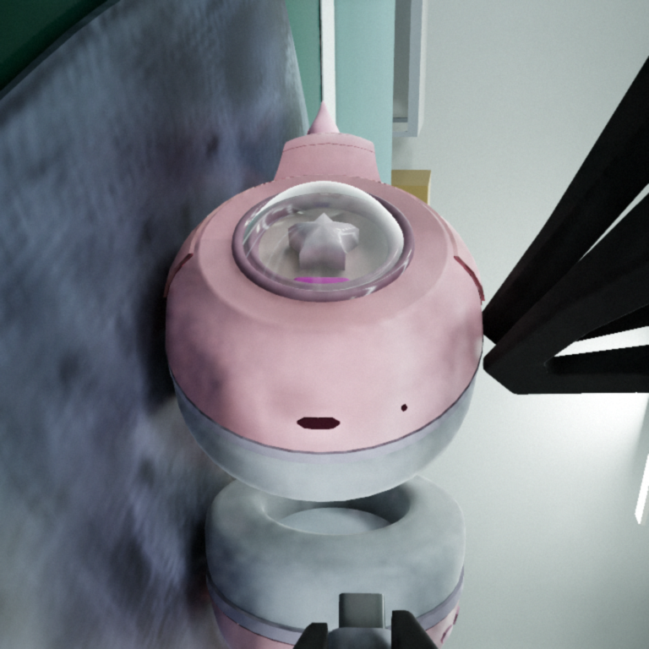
From point (629, 175), how far is the pink headphones at (356, 329)? -> 0.065m.
Depth of the pink headphones at (356, 329) from the viewer? -> 0.134m.
Length of the straight line joining point (91, 203) and point (56, 532)? -> 0.069m.
Tell me which of point (570, 265) and point (31, 149) is more distant from the lens. -> Point (570, 265).
Roughly how far is point (35, 383) from point (62, 220) in the actual scene? -> 0.033m.
